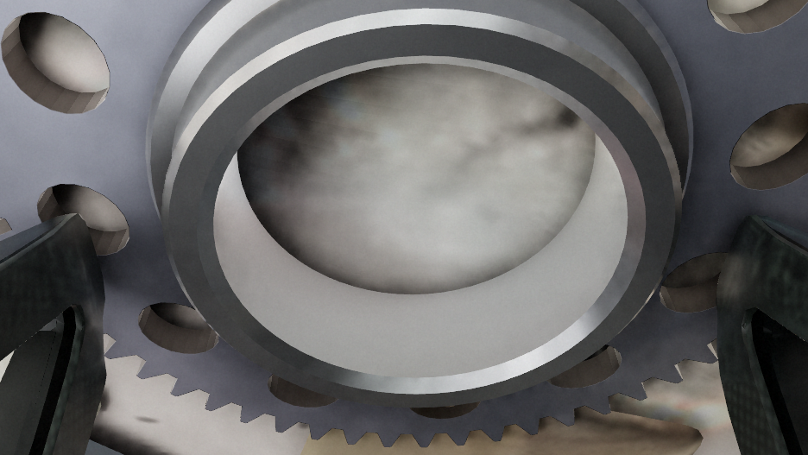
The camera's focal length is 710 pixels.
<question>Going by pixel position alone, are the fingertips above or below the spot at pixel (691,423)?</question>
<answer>above</answer>
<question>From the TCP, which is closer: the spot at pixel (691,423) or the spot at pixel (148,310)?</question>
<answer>the spot at pixel (148,310)</answer>
